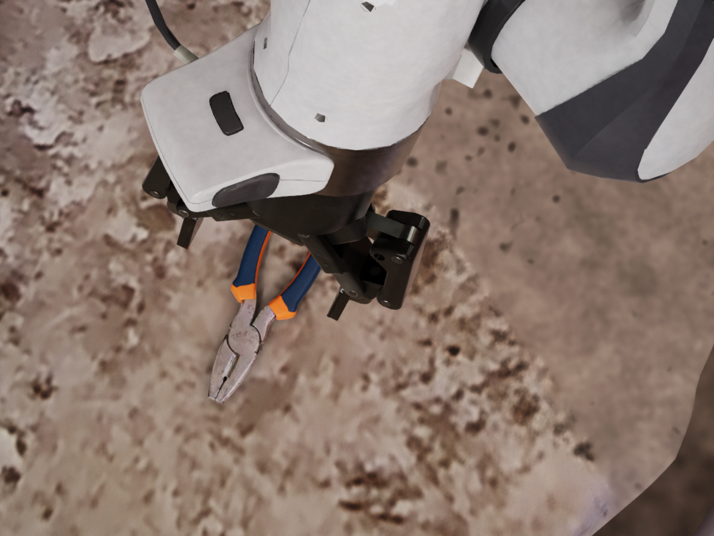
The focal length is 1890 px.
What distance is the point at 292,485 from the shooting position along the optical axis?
1.35 meters

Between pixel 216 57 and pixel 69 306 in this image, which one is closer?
pixel 216 57

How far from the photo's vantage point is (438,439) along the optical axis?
1.36 meters

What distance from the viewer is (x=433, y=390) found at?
4.503 feet

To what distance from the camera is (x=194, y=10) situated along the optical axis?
1.43 m

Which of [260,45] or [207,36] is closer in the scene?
[260,45]

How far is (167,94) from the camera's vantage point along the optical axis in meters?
0.86

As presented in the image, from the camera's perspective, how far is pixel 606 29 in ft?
2.58

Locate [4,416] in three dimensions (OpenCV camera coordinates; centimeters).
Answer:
(-25.3, 10.6, 135.0)

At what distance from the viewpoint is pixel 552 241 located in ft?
4.61

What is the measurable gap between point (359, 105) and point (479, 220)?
1.965ft

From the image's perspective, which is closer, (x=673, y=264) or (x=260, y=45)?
(x=260, y=45)

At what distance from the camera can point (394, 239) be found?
3.150ft

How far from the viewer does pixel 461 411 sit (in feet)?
4.49

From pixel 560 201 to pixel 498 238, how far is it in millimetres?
55

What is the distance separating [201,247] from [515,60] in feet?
1.97

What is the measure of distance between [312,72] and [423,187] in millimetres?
612

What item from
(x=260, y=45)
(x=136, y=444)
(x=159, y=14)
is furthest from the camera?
(x=136, y=444)

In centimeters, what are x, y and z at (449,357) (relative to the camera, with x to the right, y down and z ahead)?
(6.8, 6.5, 137.9)

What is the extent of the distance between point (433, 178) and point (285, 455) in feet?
0.77

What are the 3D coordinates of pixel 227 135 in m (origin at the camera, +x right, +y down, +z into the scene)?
(-0.058, -0.060, 0.853)

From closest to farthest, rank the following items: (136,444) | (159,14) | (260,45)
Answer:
(260,45)
(159,14)
(136,444)

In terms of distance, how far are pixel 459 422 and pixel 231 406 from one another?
166mm
